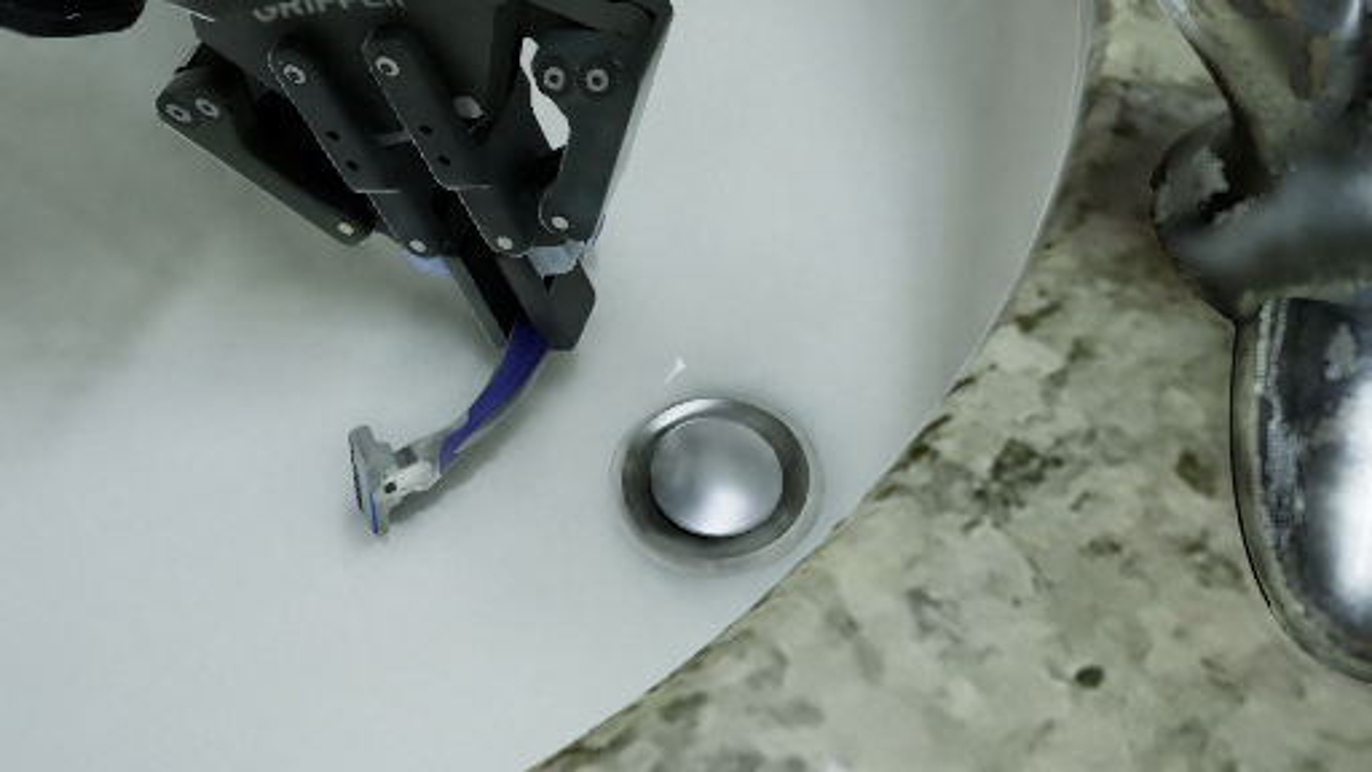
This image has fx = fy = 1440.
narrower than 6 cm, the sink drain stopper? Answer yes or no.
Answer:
yes
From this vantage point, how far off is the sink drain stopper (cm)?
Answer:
roughly 38.6 cm
